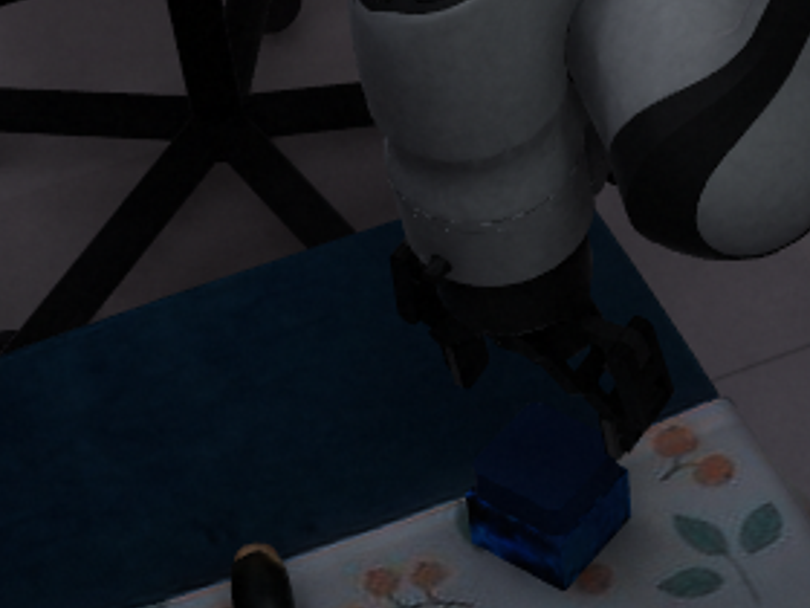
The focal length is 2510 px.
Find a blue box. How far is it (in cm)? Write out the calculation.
Pixel: (545, 511)
Edge pixels: (511, 564), (586, 425)
Size in the image = √((586 - 511)² + (564 - 425)²) = 158 px
Actual size ≈ 8.5 cm
Distance = focal length × actual size / size in the image = 2510 × 8.5 / 158 = 135.0 cm
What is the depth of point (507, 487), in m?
1.292
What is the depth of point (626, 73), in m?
1.009
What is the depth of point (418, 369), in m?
1.437
